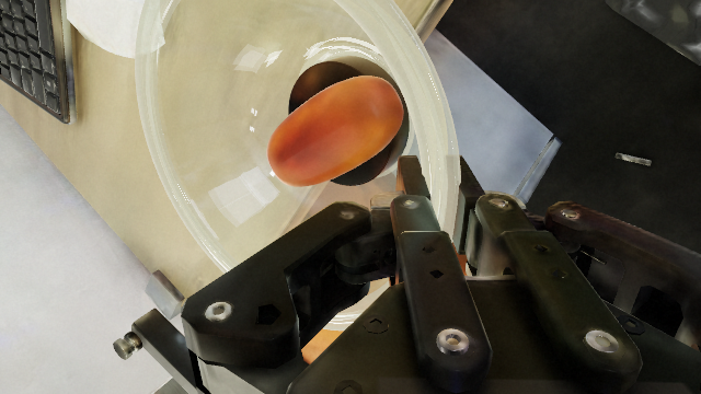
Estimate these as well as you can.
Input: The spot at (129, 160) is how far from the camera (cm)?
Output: The spot at (129, 160) sits about 47.7 cm away.
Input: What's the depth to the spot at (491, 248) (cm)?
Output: 11.5 cm, roughly.
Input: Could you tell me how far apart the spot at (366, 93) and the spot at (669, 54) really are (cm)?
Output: ~81.1 cm
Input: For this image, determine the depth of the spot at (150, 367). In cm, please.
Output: That's 52.9 cm.
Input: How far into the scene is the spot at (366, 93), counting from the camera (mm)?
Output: Around 185 mm.
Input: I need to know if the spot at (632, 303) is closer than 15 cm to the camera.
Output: yes
